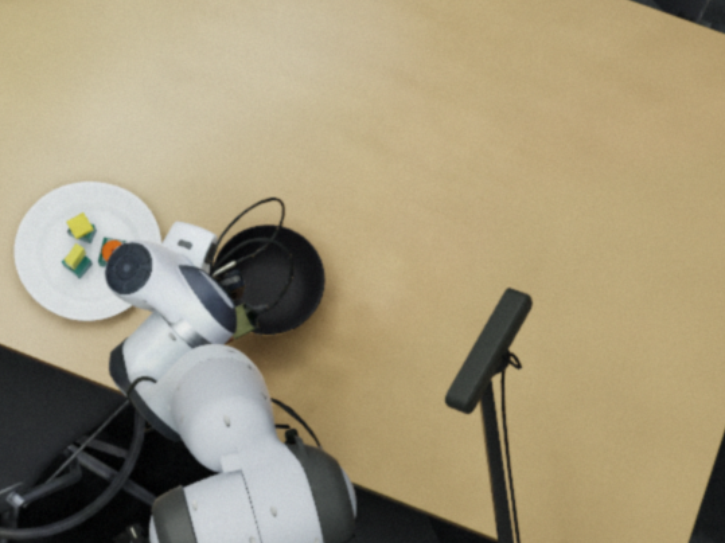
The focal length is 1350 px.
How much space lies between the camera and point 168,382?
1511 mm

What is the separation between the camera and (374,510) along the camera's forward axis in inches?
83.10

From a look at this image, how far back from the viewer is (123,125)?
2.15m

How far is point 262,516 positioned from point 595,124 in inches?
42.72

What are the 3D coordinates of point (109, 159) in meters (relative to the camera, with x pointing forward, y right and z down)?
(2.133, -0.402, -0.179)

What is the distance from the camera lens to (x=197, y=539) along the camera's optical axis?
1348mm

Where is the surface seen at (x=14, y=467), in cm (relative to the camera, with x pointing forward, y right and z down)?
(220.6, -58.1, 32.6)

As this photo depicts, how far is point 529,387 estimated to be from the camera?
2075mm

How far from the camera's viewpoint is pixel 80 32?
7.189 ft

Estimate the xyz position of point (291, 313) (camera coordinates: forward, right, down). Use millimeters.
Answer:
(2077, -110, 65)

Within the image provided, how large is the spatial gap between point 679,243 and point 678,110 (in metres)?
0.22

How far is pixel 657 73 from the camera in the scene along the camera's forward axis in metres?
2.24

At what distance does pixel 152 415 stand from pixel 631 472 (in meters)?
0.83

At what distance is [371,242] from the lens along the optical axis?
212.4cm

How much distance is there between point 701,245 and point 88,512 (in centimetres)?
133.9

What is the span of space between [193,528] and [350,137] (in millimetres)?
962

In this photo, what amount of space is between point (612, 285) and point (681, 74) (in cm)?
37.8

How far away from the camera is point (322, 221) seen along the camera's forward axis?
6.982 feet
